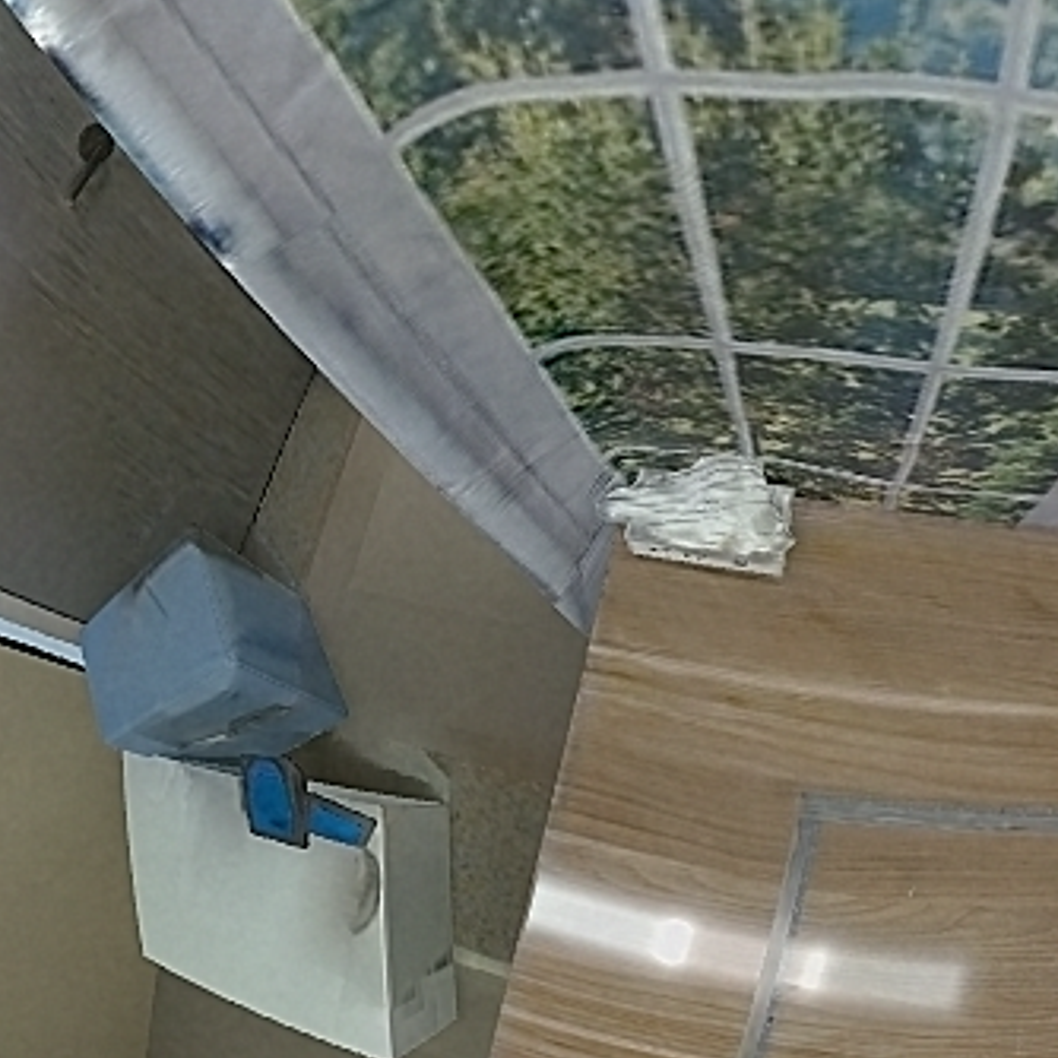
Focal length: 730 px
the white box near (350, 945) depth from viewpoint:
1016 millimetres
the crumpled tissue near (730, 505) length:
144 millimetres
the crumpled tissue near (730, 505) width:
70 millimetres
the crumpled tissue near (730, 505) vs the blue bin near (166, 682) nearer camera:
the crumpled tissue
